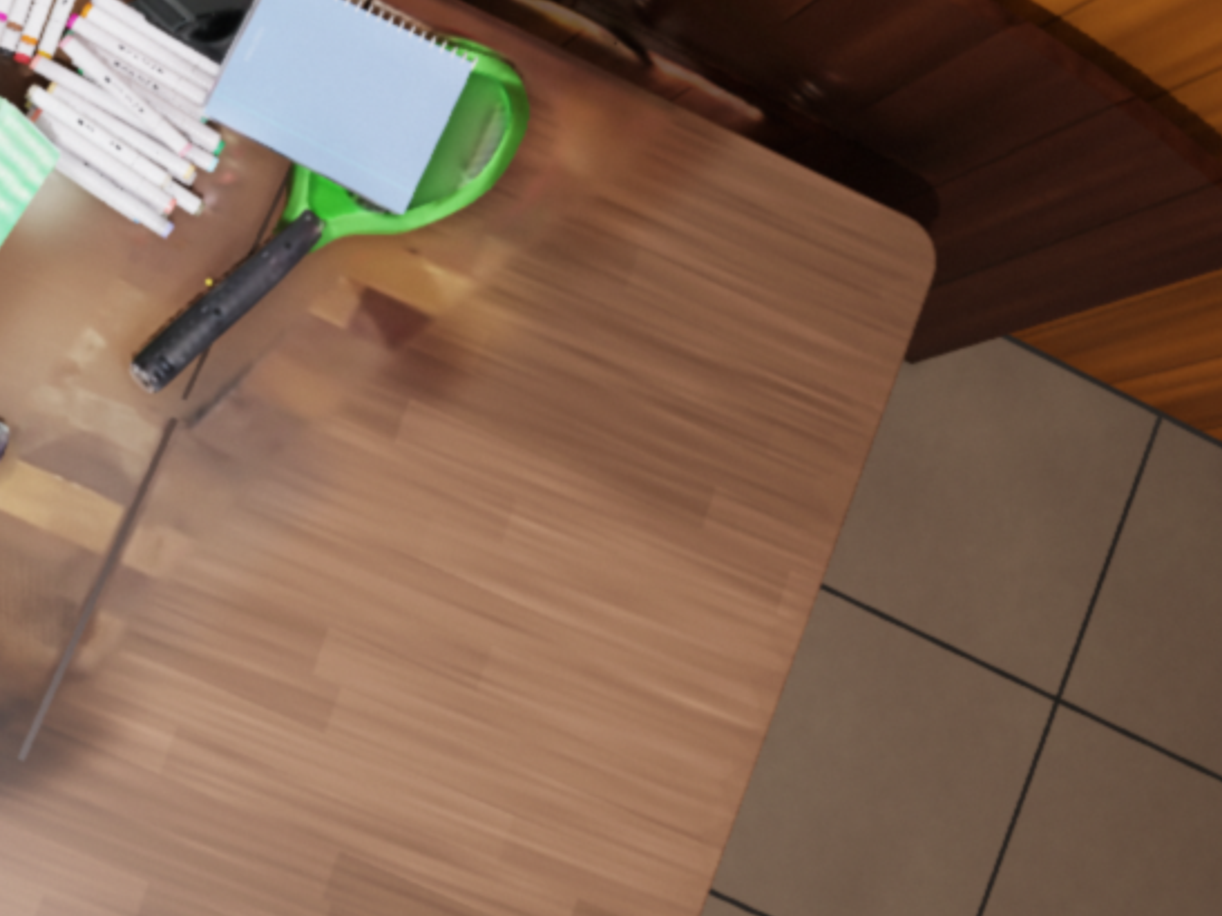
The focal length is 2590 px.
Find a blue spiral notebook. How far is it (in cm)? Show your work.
Location: (327, 52)
Edges: (236, 35), (439, 137)
Size in pixels = √((439 - 236)² + (137 - 35)²) = 227 px
Actual size ≈ 21.0 cm
Distance = focal length · actual size / size in pixels = 2590 · 21.0 / 227 = 239.6 cm
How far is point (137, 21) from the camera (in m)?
2.38
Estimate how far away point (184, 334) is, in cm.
232.4
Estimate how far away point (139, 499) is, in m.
2.33
